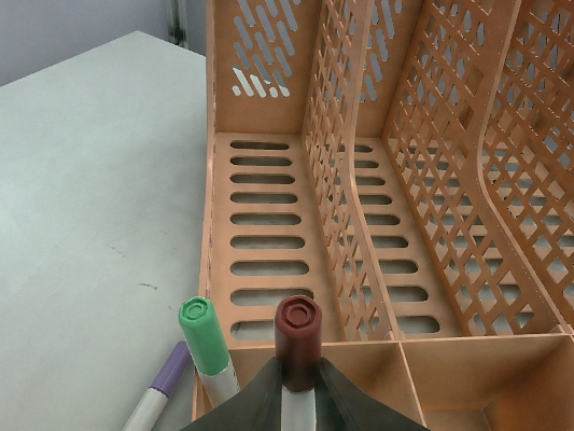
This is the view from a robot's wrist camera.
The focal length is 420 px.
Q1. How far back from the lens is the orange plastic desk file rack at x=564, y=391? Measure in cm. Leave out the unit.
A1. 18.8

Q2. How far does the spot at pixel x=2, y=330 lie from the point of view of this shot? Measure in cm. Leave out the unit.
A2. 25.5

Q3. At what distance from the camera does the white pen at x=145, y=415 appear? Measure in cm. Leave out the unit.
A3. 21.8

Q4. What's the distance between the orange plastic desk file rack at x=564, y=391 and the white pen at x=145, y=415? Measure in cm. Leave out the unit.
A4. 20.1

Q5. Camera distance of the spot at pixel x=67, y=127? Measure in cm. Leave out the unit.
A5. 39.8

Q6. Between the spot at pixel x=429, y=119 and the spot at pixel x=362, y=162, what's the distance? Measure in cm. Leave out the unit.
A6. 10.0

